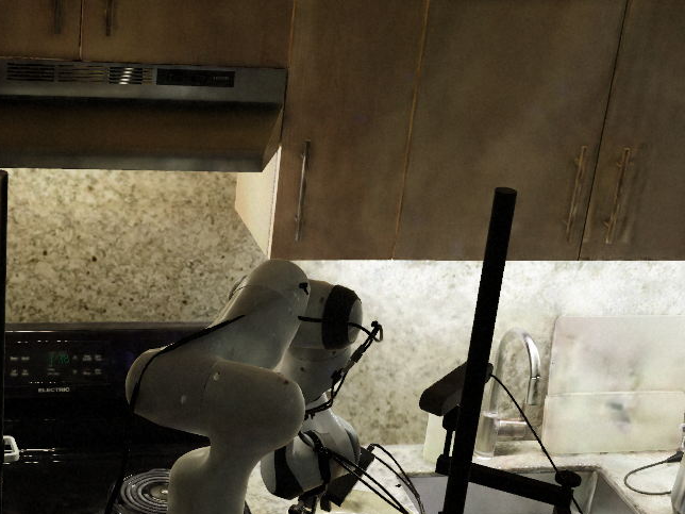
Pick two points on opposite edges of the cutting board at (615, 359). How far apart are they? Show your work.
Actual size ≈ 19.2 cm
Opposite edges: (614, 315), (616, 391)
Size in the image = √((616 - 614)² + (391 - 315)²) = 76 px
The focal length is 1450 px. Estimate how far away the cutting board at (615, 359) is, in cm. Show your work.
Depth = focal length × actual size / size in the image = 1450 × 19.2 / 76 = 366.3 cm
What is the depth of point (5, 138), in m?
2.476
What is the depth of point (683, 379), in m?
3.518
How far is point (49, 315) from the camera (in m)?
3.078
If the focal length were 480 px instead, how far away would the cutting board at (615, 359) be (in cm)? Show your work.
Depth = focal length × actual size / size in the image = 480 × 19.2 / 76 = 121.3 cm
